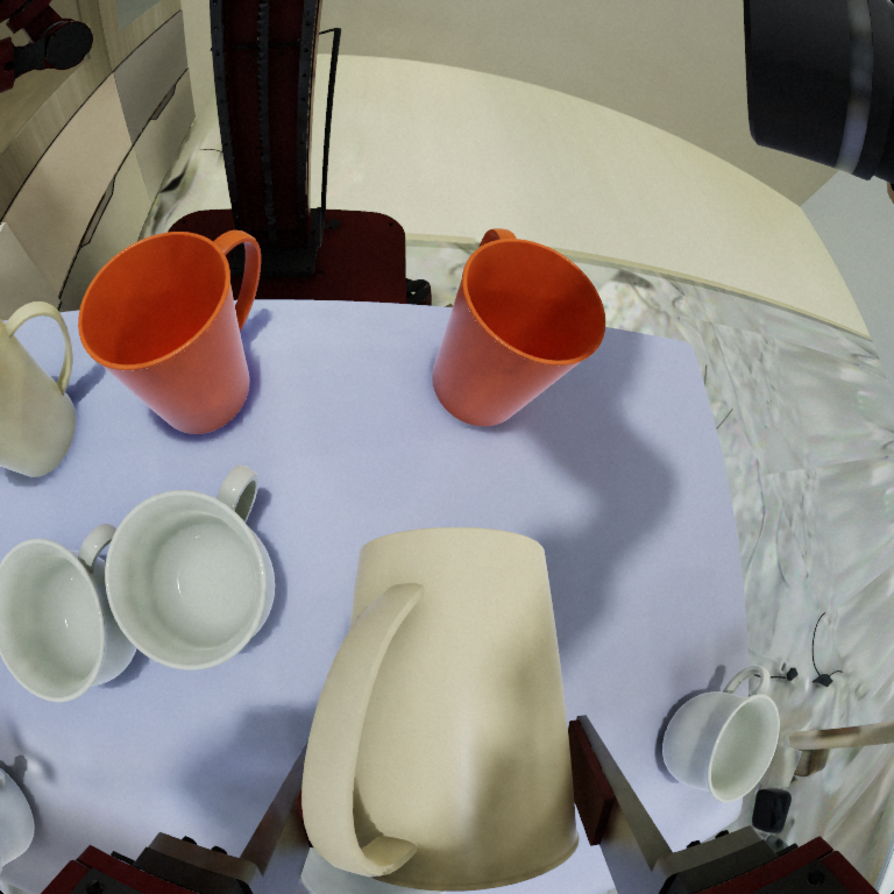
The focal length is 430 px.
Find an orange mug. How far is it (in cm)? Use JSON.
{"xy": [512, 320], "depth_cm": 28.7}
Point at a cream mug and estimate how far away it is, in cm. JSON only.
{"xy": [441, 636], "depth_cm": 10.9}
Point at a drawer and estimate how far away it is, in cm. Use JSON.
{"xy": [157, 158], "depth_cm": 100.4}
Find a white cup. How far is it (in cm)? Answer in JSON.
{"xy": [712, 743], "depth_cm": 20.0}
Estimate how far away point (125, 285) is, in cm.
17.9
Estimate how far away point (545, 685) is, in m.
0.11
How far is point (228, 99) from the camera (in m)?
0.42
